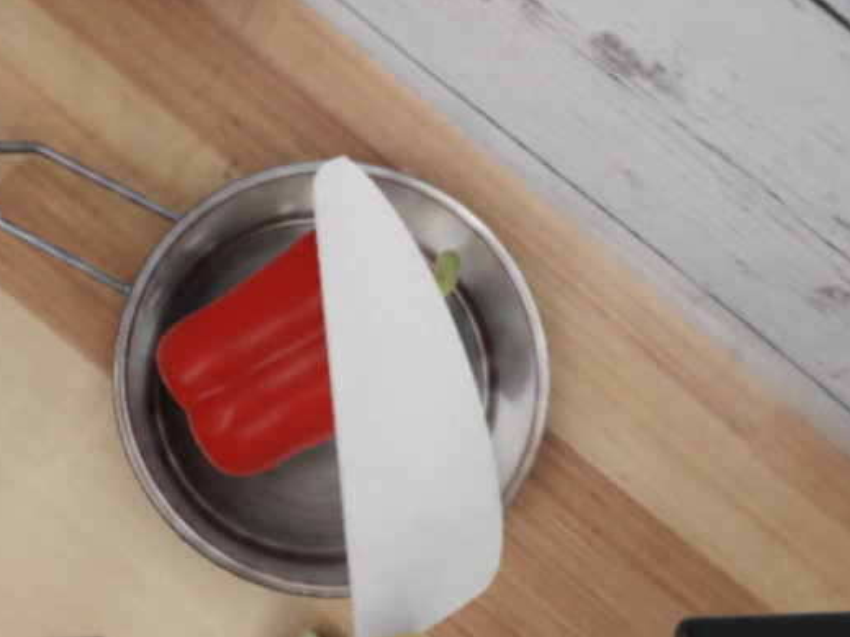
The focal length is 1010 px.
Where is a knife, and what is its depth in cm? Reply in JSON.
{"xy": [398, 564], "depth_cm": 15.6}
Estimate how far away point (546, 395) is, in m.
0.233
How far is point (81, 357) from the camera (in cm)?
24.4
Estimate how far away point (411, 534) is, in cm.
15.7
